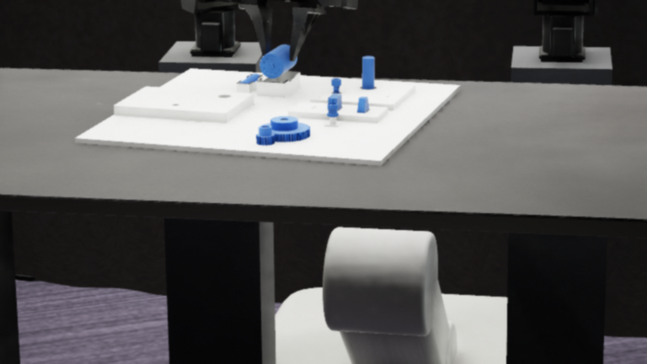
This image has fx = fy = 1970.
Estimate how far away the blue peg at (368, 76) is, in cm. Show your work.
Actual size ≈ 4.3 cm
Endpoints: (368, 56), (368, 89)
Size in pixels = 89 - 56 = 33 px
Distance = focal length * actual size / size in pixels = 1970 * 4.3 / 33 = 256.7 cm
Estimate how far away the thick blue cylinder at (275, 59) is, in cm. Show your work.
Actual size ≈ 3.3 cm
Endpoints: (270, 51), (284, 72)
Size in pixels = sqrt((284 - 270)^2 + (72 - 51)^2) = 25 px
Distance = focal length * actual size / size in pixels = 1970 * 3.3 / 25 = 260.0 cm
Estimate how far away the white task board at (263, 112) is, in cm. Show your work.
Actual size ≈ 38.7 cm
Endpoints: (118, 102), (422, 124)
Size in pixels = sqrt((422 - 118)^2 + (124 - 102)^2) = 305 px
Distance = focal length * actual size / size in pixels = 1970 * 38.7 / 305 = 250.0 cm
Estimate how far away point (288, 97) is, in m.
2.56
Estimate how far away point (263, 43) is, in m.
2.58
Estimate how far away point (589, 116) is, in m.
2.48
